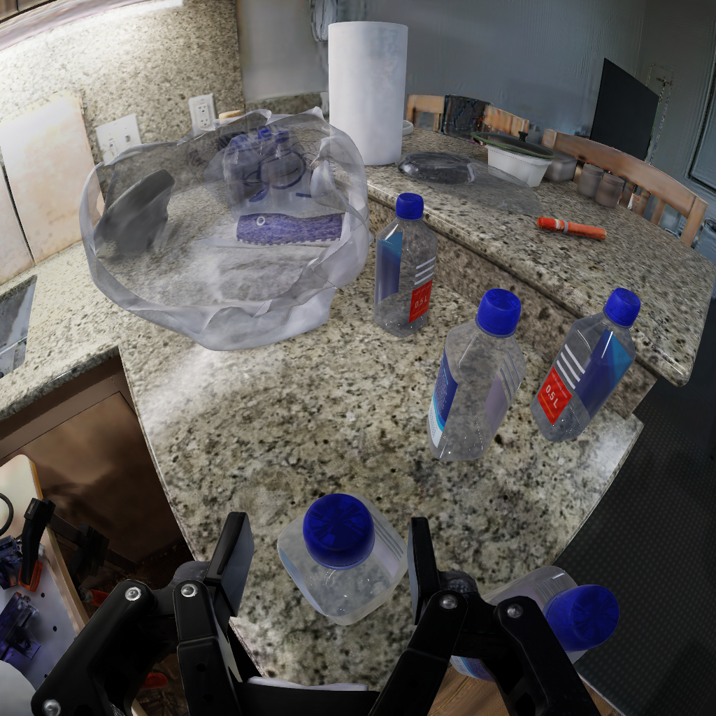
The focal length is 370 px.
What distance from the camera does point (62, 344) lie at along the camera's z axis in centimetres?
47.6

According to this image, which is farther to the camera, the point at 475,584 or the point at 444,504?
the point at 444,504

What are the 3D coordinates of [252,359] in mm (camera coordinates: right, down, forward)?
(-133, 2, 451)

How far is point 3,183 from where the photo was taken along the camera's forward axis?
533 millimetres

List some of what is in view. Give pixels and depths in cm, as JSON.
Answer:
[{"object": "cutting board", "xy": [30, 154], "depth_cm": 54.3}, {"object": "wooden chair", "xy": [412, 117], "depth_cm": 108.9}, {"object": "white paper towel roll", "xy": [366, 103], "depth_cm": 55.2}, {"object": "empty water bottle", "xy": [468, 367], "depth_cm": 25.9}, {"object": "plastic bag", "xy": [284, 213], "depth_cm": 60.7}]

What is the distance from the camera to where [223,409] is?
1.303 feet

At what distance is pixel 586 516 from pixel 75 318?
0.804 m

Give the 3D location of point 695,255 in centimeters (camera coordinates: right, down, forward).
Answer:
(66.1, -20.1, 48.6)

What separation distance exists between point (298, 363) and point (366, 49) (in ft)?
1.790

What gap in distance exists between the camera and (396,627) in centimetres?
24.3

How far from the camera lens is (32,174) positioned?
1.874 ft

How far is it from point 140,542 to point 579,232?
48.16 inches

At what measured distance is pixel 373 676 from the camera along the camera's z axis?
21.3 centimetres

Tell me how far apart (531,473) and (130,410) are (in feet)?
2.117

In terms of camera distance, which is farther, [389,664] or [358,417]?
[358,417]

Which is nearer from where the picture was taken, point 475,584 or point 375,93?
point 475,584

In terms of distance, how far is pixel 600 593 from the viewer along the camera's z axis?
0.354ft

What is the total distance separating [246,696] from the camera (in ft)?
0.192
